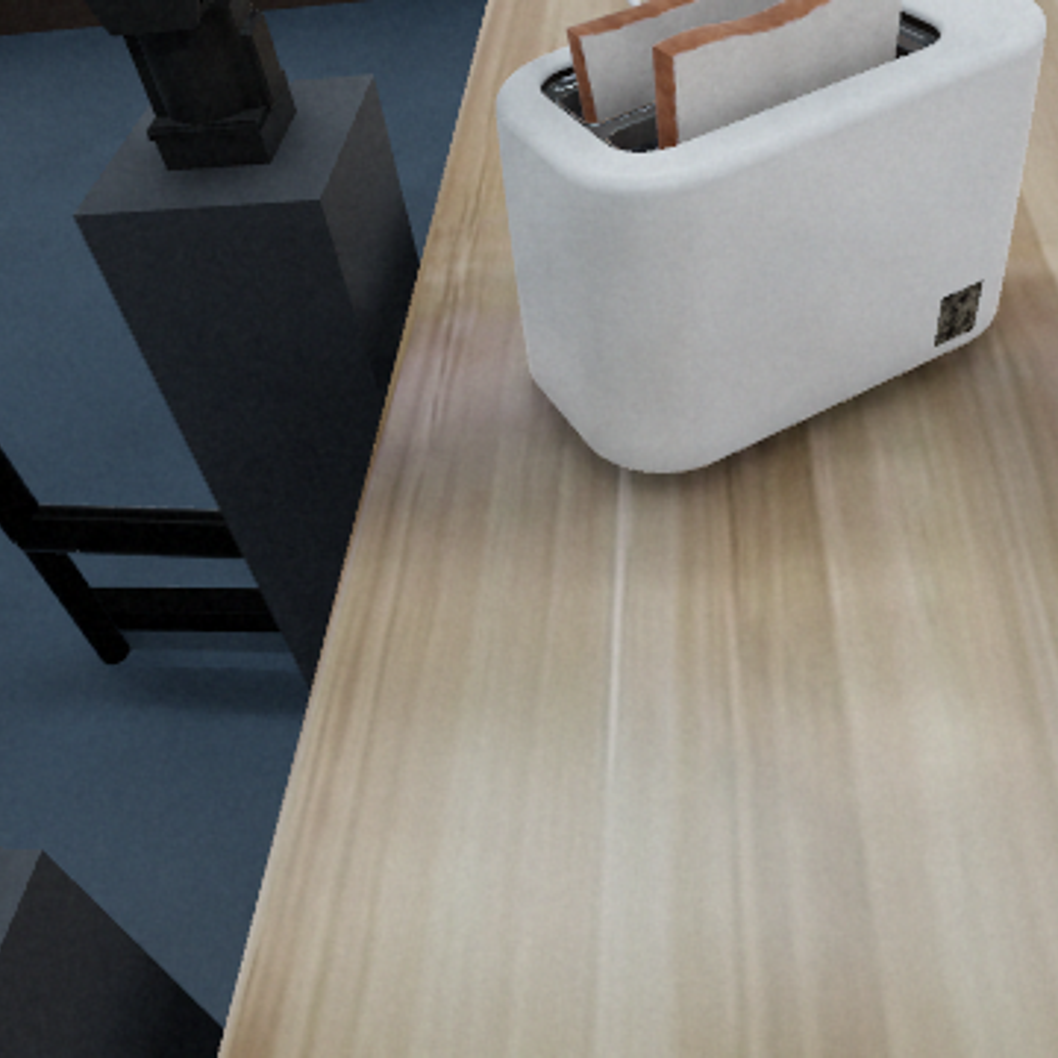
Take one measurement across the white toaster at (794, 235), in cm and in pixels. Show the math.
Real size: about 21.9 cm
Endpoints: (514, 274), (1016, 205)
Size in the image = sqrt((1016 - 514)^2 + (274 - 205)^2) = 507 px
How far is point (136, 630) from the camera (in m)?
1.436
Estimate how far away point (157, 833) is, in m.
1.264
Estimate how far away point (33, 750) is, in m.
1.367
